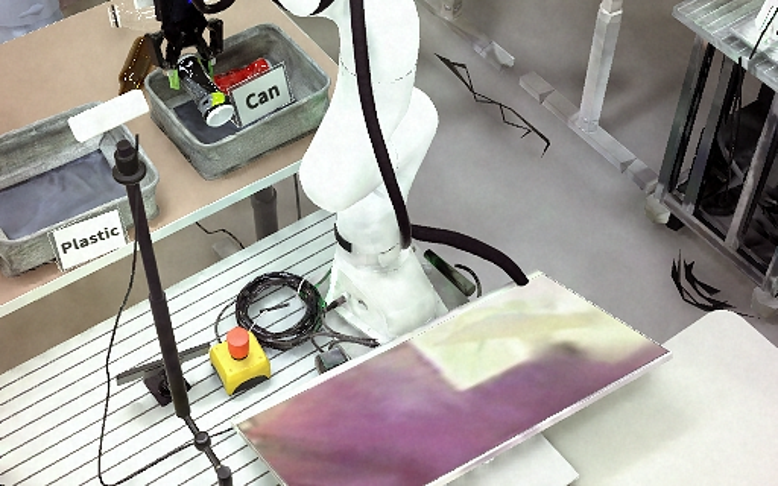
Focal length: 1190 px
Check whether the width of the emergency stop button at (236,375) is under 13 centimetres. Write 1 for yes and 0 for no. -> 1
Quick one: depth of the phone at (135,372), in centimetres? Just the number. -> 186
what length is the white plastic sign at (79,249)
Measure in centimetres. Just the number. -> 12
